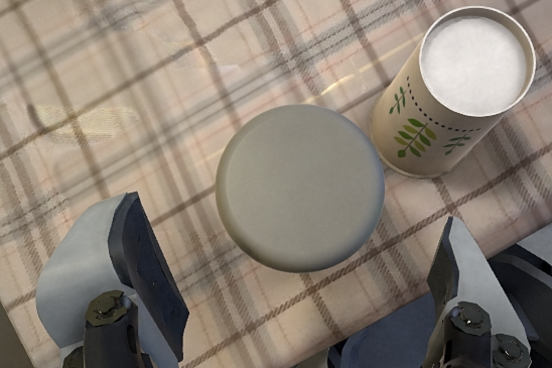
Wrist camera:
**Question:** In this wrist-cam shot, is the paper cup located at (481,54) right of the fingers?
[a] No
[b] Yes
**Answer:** b

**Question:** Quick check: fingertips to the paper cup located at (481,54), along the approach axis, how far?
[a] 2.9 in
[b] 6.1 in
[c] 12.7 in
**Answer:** a

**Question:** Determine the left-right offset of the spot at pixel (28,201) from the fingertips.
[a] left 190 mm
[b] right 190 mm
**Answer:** a

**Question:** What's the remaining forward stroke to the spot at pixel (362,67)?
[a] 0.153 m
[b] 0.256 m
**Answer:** a

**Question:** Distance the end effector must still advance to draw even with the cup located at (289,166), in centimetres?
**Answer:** 1.5 cm

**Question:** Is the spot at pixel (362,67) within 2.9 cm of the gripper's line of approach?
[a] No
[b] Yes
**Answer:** a

